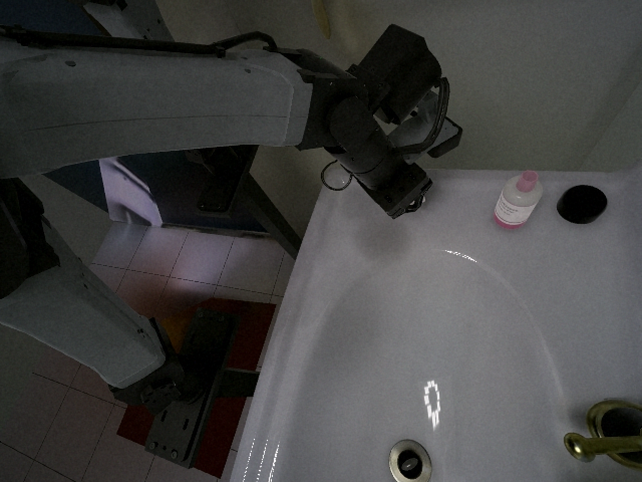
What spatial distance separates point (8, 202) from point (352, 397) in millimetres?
486

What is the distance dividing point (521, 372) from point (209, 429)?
46.61 inches

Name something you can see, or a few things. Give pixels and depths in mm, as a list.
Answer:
- white pink lotion bottle (516, 190): 396 mm
- yellowish-brown utensil (322, 25): 471 mm
- sink drain stopper (414, 463): 476 mm
- short black cylinder (584, 201): 437 mm

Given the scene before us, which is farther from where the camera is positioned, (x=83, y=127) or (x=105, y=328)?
(x=105, y=328)

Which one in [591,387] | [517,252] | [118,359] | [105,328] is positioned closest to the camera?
[105,328]

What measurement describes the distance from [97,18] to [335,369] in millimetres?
540

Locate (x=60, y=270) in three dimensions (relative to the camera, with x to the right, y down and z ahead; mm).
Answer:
(-171, 19, 207)

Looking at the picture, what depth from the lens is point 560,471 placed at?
0.343m

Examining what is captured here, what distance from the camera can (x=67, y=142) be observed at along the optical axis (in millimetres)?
159

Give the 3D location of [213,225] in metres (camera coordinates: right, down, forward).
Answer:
(-0.554, -0.080, 1.614)

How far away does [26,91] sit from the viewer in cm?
13.7

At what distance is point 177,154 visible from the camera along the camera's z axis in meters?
1.056

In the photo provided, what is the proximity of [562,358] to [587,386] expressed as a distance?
0.034 meters

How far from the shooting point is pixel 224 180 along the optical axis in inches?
24.68

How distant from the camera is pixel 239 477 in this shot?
1.333 feet

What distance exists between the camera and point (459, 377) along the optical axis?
1.618 ft

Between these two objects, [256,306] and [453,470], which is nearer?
[453,470]

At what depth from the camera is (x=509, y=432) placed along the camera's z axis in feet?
1.371
